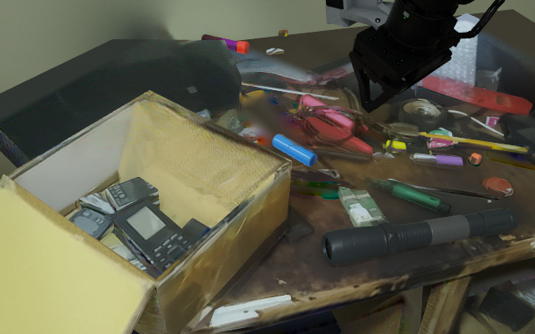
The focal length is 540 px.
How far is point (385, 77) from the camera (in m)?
0.556
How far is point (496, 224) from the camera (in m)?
0.609
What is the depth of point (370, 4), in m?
0.572
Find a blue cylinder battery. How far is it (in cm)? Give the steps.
Pixel: (303, 153)
Edges: (273, 138), (315, 161)
Size in the image = √((315 − 273)² + (161 − 138)²) = 48 px
True size ≈ 6.7 cm
Distance = focal length × true size ÷ size in the image = 540 × 6.7 ÷ 48 = 75.4 cm
